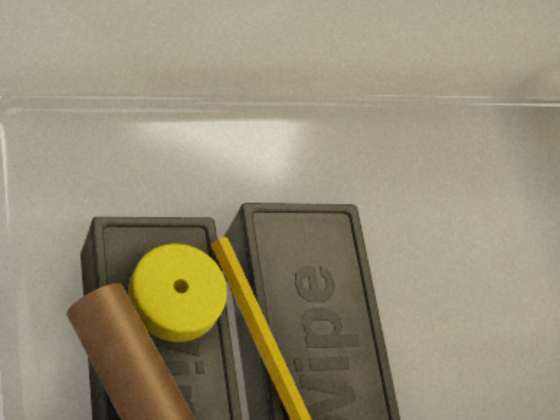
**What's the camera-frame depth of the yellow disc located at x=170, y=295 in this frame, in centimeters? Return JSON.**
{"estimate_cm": 37.4}

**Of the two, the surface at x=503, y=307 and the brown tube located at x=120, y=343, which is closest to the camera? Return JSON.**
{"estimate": "brown tube located at x=120, y=343"}

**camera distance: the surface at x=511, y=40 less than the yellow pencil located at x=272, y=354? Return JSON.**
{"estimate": false}

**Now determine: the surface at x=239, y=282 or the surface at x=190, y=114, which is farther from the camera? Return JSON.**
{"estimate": "surface at x=190, y=114"}

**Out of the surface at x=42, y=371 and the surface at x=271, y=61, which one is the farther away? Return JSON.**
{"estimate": "surface at x=271, y=61"}

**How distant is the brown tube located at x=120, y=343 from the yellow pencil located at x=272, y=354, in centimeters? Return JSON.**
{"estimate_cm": 5.9}

